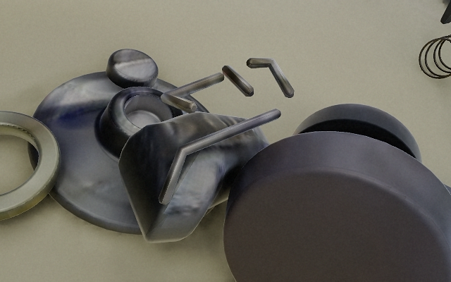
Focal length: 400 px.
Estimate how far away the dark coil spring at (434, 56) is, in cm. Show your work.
True size ~ 2.7 cm
Opposite edges: (434, 38), (434, 78)
Apparent size = 78 - 38 = 40 px
Depth = focal length * true size / apparent size = 400 * 2.7 / 40 = 27.0 cm
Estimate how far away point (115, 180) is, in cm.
12.6
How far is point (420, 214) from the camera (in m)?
0.086
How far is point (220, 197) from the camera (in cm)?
12.0
